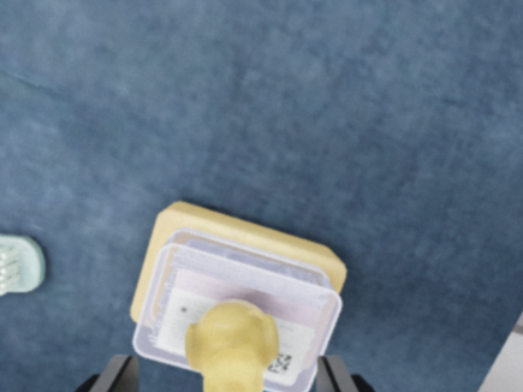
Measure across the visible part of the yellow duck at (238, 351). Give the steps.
True size ~ 3.6 cm
Endpoints: (185, 351), (278, 351)
Apparent size = 278 - 185 = 93 px
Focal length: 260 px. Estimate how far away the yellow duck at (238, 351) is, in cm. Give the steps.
Distance = focal length * true size / apparent size = 260 * 3.6 / 93 = 10.1 cm
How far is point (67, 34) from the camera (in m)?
0.154
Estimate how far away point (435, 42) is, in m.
0.156
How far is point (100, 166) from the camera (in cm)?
16.3
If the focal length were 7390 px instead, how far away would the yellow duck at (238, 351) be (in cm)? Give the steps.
Distance = focal length * true size / apparent size = 7390 * 3.6 / 93 = 286.1 cm
